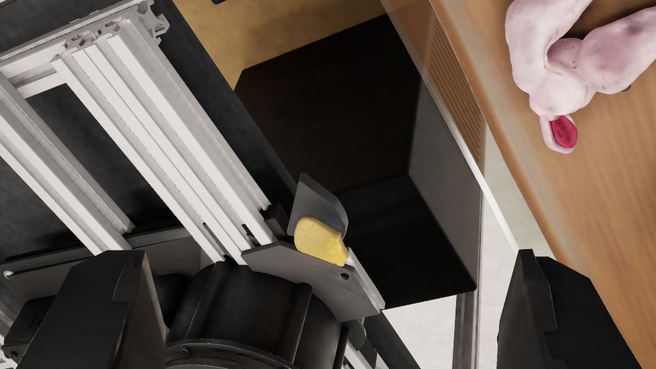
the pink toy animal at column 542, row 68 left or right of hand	right
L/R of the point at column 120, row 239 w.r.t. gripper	left
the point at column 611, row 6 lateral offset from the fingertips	10.4 cm right
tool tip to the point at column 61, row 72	26.8 cm
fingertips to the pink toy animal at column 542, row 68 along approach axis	15.9 cm
